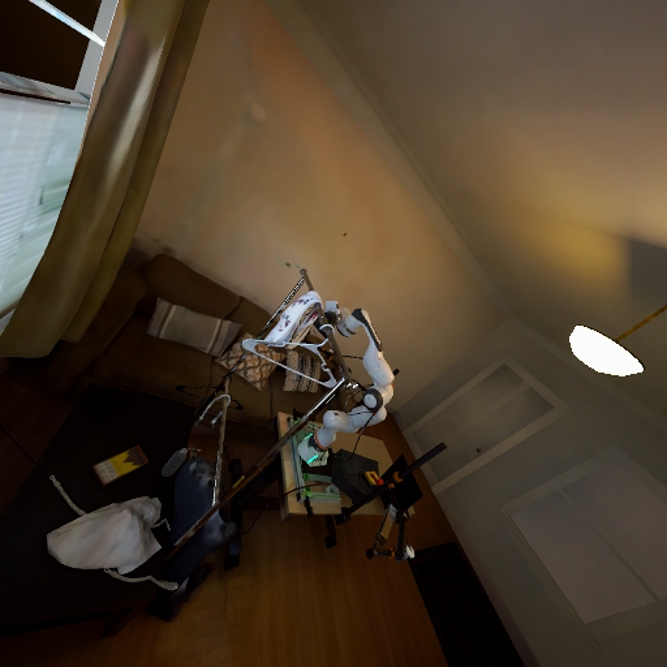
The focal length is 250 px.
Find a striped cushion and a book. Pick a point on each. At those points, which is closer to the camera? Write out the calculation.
Striped cushion: pixel (214, 335), depth ≈ 203.6 cm
Book: pixel (106, 470), depth ≈ 111.8 cm
Compare the depths: 111.8 < 203.6
Closer to the camera: book
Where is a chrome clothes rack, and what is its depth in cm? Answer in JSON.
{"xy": [216, 503], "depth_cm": 92.2}
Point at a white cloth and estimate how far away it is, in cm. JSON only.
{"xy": [78, 543], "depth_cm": 90.8}
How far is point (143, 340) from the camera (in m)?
1.760
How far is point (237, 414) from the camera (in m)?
1.907
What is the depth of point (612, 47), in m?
0.665
